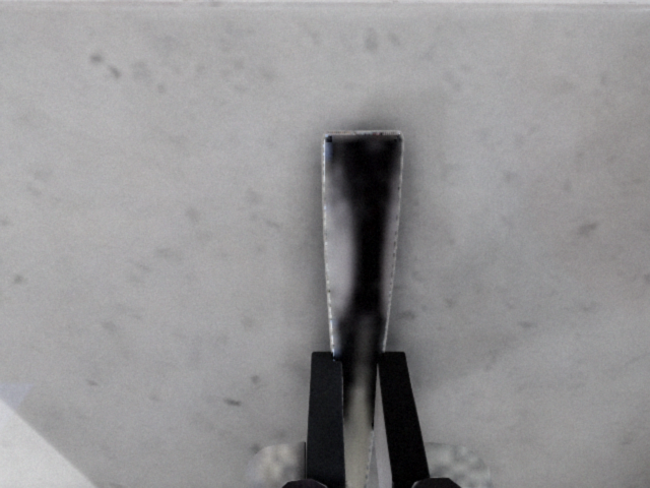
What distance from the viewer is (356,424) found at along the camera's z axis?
132 mm

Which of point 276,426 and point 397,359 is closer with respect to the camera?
point 397,359

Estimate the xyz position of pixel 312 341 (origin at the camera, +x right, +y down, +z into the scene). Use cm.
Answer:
(-0.3, 2.4, 13.3)

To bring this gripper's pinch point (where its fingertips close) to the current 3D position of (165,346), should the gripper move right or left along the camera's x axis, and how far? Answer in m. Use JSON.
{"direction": "left", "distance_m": 0.048}

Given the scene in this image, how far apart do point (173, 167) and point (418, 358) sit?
0.247 ft

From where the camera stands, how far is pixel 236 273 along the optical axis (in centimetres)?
12.5

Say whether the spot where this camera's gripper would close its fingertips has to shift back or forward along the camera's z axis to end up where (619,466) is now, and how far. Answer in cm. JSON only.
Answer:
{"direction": "forward", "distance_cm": 1.9}

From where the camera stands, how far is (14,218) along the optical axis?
119 mm

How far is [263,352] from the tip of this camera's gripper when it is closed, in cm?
2.4

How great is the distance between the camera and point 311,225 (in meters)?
0.120

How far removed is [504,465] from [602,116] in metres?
0.099

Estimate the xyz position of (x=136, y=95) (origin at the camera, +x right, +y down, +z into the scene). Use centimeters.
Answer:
(-3.8, -3.0, 10.7)

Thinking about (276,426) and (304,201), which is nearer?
(304,201)

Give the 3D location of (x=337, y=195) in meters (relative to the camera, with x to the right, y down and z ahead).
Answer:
(0.003, -0.010, 0.109)

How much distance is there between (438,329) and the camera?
0.433 ft

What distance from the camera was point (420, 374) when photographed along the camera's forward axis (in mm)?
138

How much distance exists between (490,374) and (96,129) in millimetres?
110

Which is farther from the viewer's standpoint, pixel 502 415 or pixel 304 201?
pixel 502 415

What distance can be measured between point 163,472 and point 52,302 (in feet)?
0.196

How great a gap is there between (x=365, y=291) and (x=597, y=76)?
6.3 cm

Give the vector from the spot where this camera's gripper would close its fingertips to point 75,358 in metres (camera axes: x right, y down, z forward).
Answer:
(-0.071, -0.006, 0.002)

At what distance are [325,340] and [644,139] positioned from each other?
0.083 m

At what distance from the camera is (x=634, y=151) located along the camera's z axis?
0.369ft

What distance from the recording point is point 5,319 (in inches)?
5.14

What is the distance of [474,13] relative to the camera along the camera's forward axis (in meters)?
0.101
